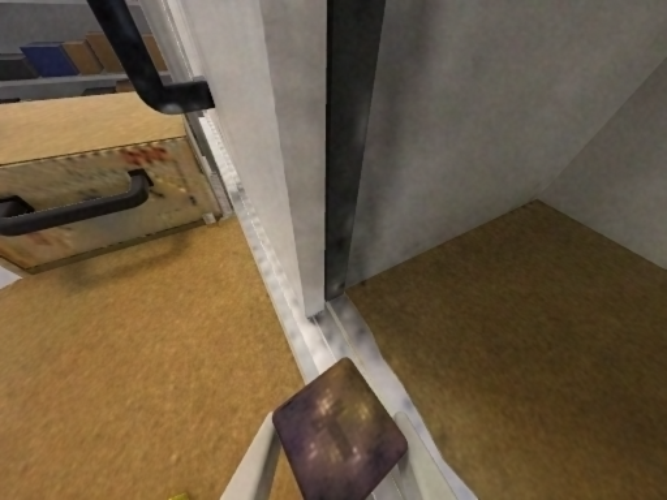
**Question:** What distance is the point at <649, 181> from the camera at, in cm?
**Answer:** 20.5

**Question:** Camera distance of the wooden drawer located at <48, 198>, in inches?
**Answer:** 16.1

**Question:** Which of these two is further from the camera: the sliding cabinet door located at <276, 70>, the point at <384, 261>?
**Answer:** point at <384, 261>

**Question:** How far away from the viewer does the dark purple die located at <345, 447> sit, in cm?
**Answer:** 7.2

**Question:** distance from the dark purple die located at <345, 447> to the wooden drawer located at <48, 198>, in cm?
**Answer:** 65.6

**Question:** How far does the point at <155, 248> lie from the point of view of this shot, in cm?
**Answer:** 52.1

